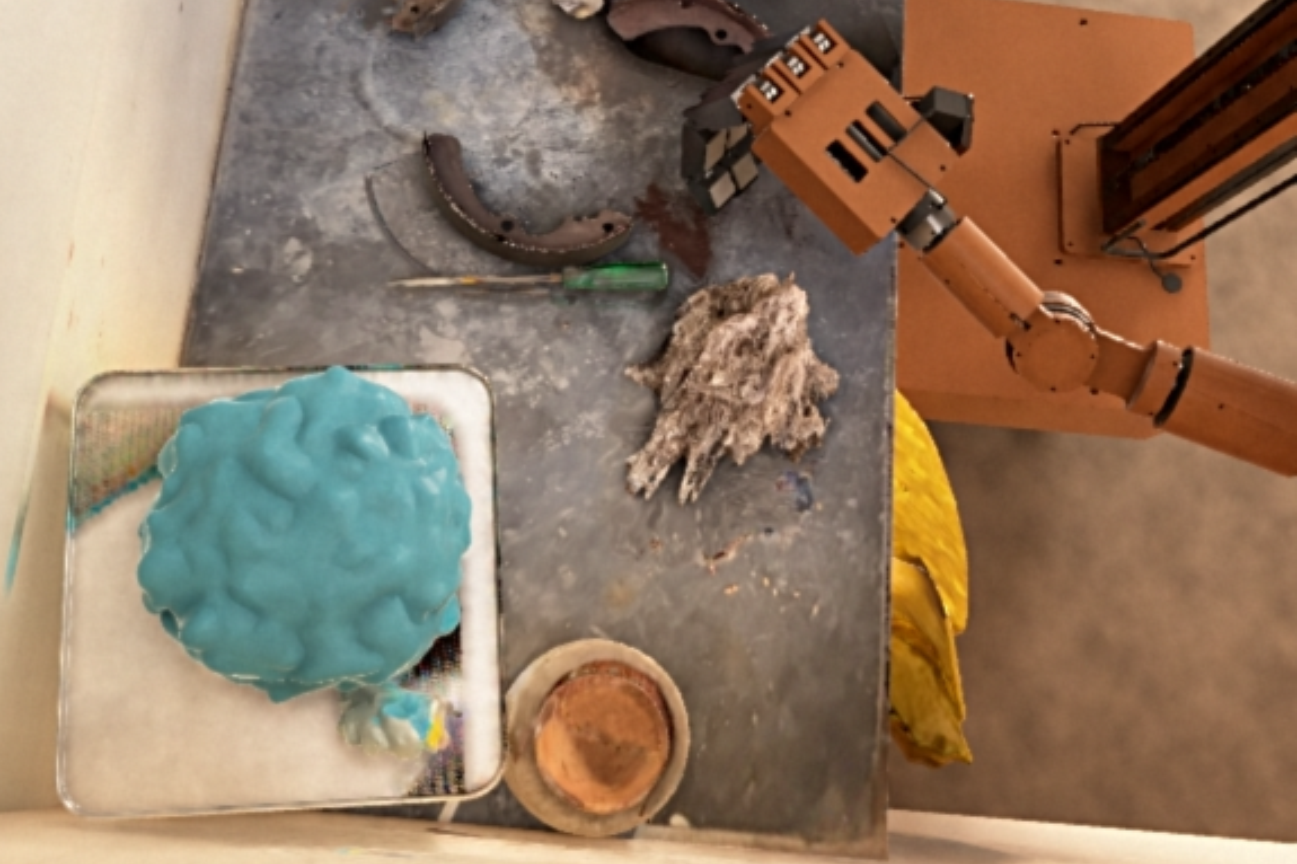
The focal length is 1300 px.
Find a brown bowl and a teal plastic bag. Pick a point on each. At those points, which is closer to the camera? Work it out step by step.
Brown bowl: pixel (587, 750), depth ≈ 95.2 cm
Teal plastic bag: pixel (337, 531), depth ≈ 66.7 cm
Compare the depths: 66.7 < 95.2
Answer: teal plastic bag
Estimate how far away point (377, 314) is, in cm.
112.5
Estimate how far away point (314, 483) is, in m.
0.674
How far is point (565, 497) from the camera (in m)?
1.106
